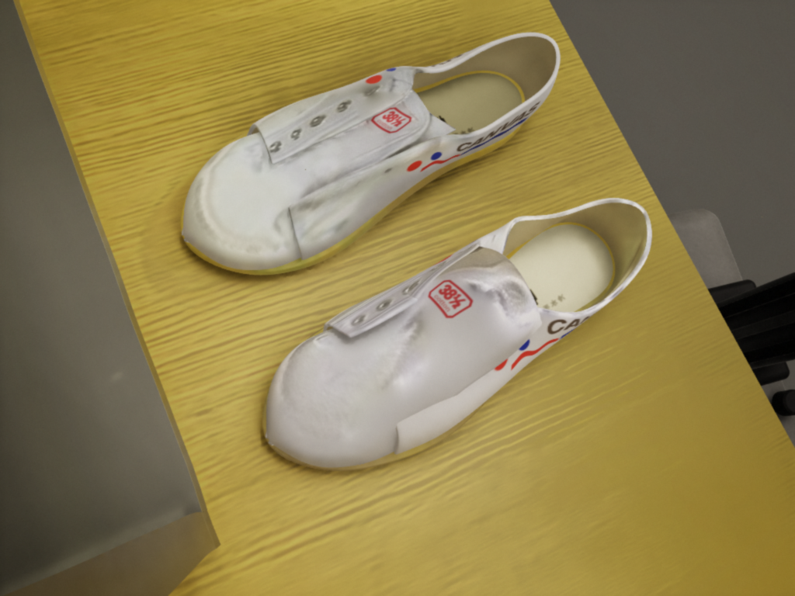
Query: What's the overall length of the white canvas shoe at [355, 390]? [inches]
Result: Looks like 10.0 inches.
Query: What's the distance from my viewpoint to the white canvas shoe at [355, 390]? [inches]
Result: Estimated at 13.7 inches.
